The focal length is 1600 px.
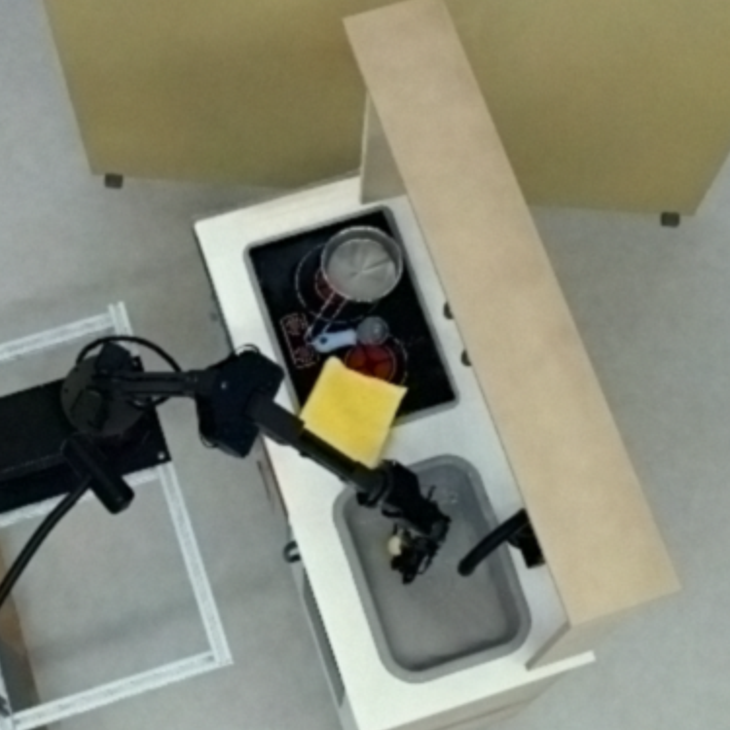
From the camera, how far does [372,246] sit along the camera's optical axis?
1986 millimetres

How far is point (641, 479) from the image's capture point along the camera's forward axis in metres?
2.617

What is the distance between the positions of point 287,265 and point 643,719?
998mm

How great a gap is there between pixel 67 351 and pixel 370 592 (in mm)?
961

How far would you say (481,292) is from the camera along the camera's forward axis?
1.514 meters

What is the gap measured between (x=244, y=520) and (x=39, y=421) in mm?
760

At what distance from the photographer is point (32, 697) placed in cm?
237.8

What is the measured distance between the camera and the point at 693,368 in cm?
268.1

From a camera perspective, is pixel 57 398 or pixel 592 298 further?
pixel 592 298

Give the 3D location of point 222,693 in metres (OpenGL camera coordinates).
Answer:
(-0.221, -0.510, -2.479)

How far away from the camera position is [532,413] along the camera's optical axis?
1.478m

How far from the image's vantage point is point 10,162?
9.025 ft

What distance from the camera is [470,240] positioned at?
1530mm

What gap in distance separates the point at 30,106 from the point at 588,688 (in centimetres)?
137.0

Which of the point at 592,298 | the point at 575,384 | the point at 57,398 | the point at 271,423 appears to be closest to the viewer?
the point at 575,384

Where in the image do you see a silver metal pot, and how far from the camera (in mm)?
(365,277), 1972 mm

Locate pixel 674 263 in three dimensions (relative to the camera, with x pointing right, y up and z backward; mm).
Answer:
(527, 173, -2740)

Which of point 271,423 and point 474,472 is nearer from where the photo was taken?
point 271,423
